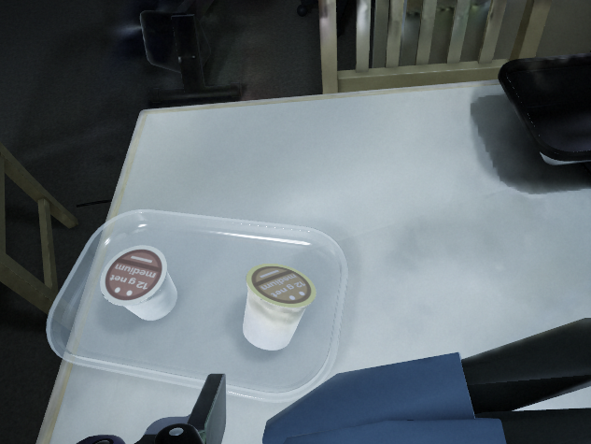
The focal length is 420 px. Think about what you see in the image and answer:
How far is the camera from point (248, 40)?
193.7cm

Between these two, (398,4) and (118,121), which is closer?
(398,4)

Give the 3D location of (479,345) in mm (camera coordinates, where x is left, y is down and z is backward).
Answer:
(-133, 89, -305)

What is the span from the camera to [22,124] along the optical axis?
1740 mm

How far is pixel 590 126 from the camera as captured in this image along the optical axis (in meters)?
0.405

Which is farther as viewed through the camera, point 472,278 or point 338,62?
point 338,62

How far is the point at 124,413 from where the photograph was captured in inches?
11.88

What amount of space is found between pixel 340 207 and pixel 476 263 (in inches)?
4.89

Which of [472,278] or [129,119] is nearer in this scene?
[472,278]

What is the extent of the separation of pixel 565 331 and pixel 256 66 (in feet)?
6.277

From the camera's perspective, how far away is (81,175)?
1533mm

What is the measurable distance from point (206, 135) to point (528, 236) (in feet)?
1.087

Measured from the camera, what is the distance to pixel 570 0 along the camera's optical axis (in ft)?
2.875

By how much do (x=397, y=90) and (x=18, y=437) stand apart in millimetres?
1172

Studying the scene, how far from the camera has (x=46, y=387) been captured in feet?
3.577

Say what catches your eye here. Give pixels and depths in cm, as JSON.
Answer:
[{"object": "chair", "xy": [16, 279], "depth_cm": 88.8}, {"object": "cup", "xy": [267, 300], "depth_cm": 27.3}]

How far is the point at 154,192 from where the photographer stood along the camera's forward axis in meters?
0.423

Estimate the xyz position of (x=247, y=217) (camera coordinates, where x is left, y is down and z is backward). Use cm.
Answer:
(4.4, -0.4, -39.3)
